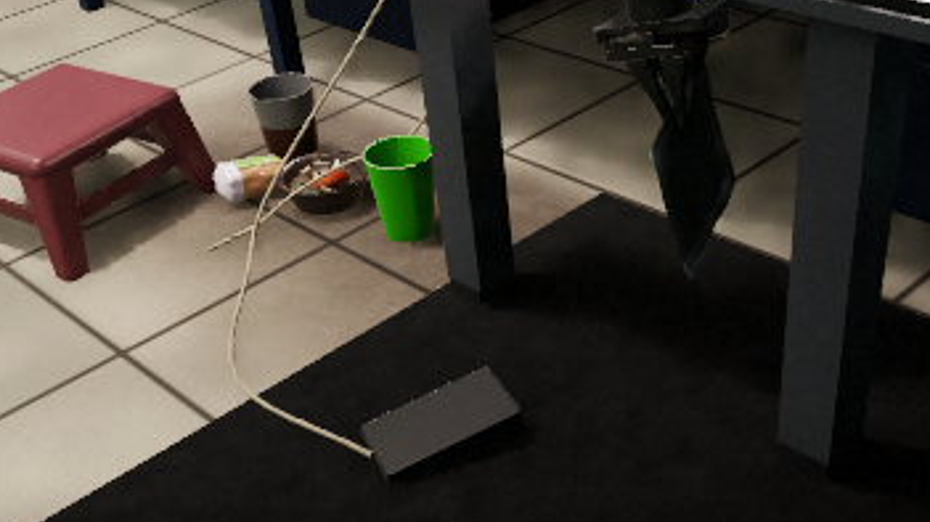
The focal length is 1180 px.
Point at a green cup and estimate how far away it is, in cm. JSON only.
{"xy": [404, 205], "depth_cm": 132.4}
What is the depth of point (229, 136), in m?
1.636
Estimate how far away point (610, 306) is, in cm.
121.8
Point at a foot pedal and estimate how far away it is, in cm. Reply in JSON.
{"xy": [470, 414], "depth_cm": 105.8}
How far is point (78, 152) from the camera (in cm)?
133.5
